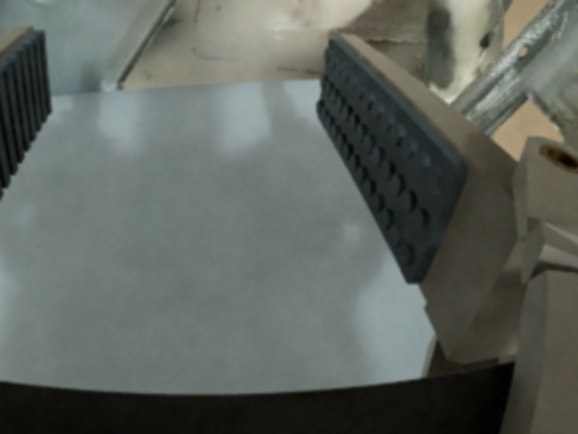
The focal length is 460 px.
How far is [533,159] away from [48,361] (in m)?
0.10

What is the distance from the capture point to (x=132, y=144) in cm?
14.3

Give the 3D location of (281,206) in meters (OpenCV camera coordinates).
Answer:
(-0.002, -0.003, 0.132)

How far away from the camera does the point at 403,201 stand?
6.2 cm

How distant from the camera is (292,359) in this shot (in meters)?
0.10

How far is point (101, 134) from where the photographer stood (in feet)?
0.48

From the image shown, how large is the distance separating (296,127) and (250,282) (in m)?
0.07

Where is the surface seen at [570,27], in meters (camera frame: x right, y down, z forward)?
(0.144, -0.086, 0.185)

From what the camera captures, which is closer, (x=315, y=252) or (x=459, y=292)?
(x=459, y=292)

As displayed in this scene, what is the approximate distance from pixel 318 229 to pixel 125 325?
0.06 m

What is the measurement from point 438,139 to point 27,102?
7.0 centimetres

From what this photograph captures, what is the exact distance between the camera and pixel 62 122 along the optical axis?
148 millimetres

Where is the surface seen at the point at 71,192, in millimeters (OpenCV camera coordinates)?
(-65, -7, 126)

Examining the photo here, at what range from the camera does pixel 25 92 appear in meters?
0.07

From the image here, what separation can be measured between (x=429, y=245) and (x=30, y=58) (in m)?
0.07

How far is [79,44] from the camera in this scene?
0.15m

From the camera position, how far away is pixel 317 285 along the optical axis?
11.5 centimetres

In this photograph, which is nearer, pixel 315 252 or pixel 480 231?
pixel 480 231

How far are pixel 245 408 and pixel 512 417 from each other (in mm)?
15

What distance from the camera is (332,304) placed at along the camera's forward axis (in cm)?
11.1
